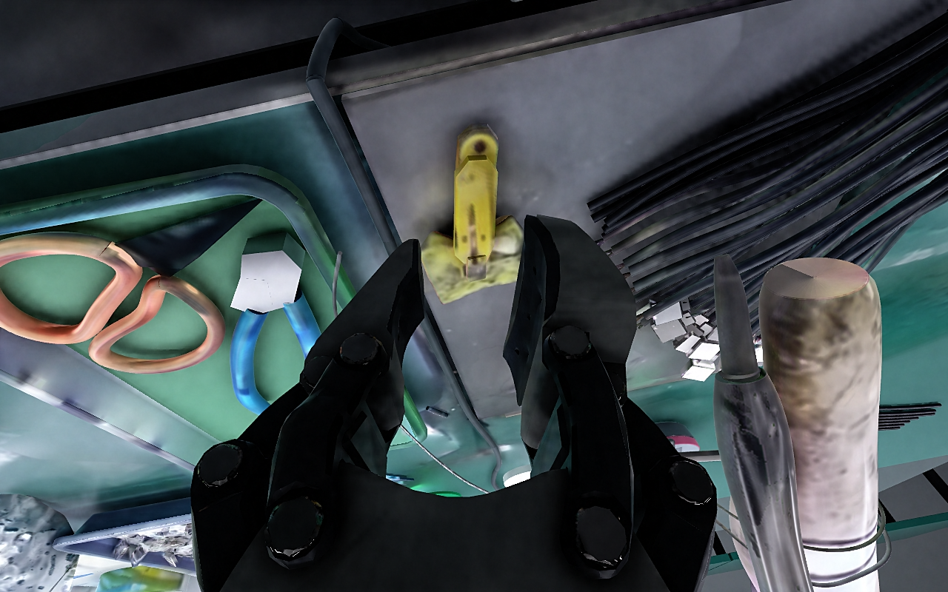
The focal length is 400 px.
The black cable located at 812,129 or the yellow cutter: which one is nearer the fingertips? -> The answer is the yellow cutter.
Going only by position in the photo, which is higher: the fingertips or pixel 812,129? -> In the photo, pixel 812,129 appears higher than the fingertips.
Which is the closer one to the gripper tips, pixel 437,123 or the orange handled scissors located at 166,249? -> That's pixel 437,123.
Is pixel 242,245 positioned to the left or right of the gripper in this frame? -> Should be left.
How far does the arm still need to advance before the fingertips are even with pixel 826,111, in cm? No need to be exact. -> About 5 cm, forward only.
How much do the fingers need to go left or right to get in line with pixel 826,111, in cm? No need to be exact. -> Something like 13 cm right.
